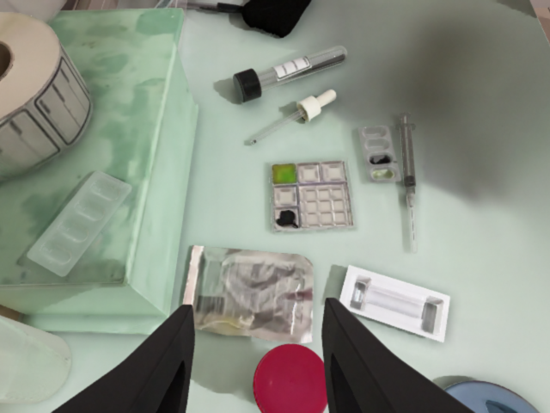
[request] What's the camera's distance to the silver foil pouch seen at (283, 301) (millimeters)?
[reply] 321 millimeters.
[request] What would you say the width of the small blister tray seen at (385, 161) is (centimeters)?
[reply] Around 3.1 centimeters across.
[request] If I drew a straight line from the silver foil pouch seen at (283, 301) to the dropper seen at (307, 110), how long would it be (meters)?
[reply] Around 0.189 meters.
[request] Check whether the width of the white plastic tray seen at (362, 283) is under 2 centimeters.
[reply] No
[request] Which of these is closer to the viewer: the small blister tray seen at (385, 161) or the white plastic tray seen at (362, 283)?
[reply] The white plastic tray is nearer.
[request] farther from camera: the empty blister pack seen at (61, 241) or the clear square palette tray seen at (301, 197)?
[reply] It would be the clear square palette tray.
